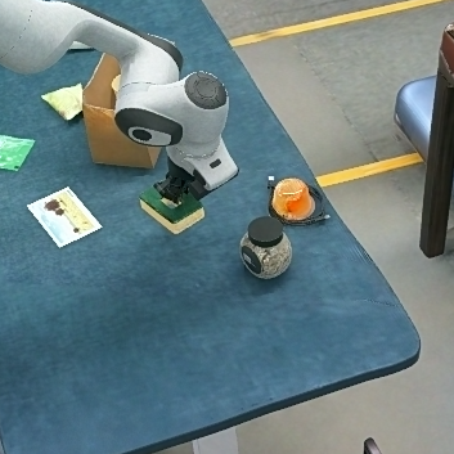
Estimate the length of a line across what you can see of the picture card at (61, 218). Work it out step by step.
Actual size ≈ 9.3 cm
Edges: (46, 231), (81, 203)
Apparent size = √((81 − 46)² + (231 − 203)²) = 45 px
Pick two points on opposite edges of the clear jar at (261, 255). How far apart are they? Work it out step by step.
Actual size ≈ 9.7 cm
Edges: (240, 255), (291, 255)
Apparent size = 291 − 240 = 51 px
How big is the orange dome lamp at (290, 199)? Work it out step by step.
Actual size ≈ 8.3 cm
Edges: (281, 180), (300, 218)
Apparent size = √((300 − 281)² + (218 − 180)²) = 42 px
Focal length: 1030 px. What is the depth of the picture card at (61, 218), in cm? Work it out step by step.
Distance from the camera = focal length × actual size ÷ apparent size = 1030 × 9.3 ÷ 45 = 212.9 cm
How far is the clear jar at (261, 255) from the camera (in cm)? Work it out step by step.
Distance from the camera = focal length × actual size ÷ apparent size = 1030 × 9.7 ÷ 51 = 195.9 cm
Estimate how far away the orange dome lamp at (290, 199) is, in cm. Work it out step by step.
Distance from the camera = focal length × actual size ÷ apparent size = 1030 × 8.3 ÷ 42 = 203.5 cm
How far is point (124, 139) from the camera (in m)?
2.06
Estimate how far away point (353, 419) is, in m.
2.58
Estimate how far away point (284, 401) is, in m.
1.72
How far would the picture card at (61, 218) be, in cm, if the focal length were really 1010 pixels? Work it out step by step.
Distance from the camera = focal length × actual size ÷ apparent size = 1010 × 9.3 ÷ 45 = 208.7 cm
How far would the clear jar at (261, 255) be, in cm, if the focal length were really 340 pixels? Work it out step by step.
Distance from the camera = focal length × actual size ÷ apparent size = 340 × 9.7 ÷ 51 = 64.7 cm
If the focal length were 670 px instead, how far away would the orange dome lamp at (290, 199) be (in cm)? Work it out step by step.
Distance from the camera = focal length × actual size ÷ apparent size = 670 × 8.3 ÷ 42 = 132.4 cm
